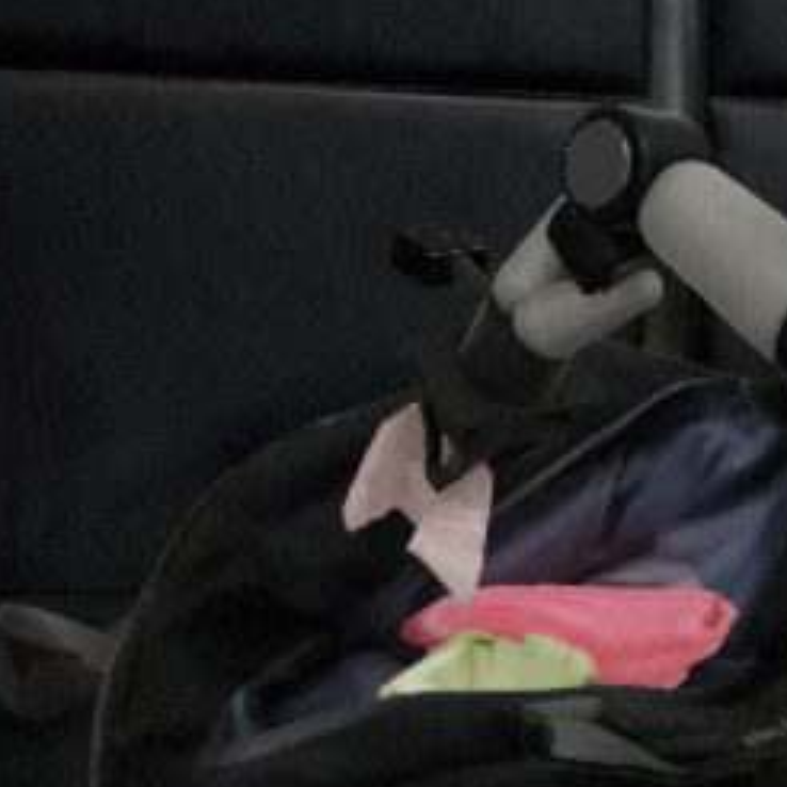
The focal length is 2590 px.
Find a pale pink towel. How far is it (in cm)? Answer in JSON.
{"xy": [401, 455], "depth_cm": 150.5}
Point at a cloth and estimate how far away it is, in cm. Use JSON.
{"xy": [663, 574], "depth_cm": 172.8}
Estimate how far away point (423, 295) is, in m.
1.789
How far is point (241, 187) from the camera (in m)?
1.748
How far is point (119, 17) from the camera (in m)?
1.714
